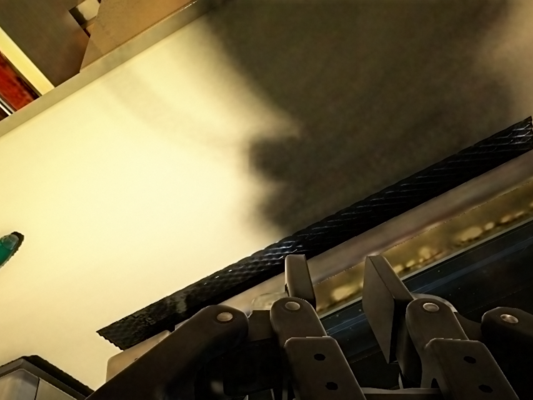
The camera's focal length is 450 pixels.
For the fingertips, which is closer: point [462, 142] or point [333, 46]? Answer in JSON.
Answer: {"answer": "point [333, 46]"}
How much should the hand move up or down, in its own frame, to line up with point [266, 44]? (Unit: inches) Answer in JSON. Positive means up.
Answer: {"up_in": 3.6}
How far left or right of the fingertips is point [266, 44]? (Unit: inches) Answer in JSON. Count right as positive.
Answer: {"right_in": -0.9}
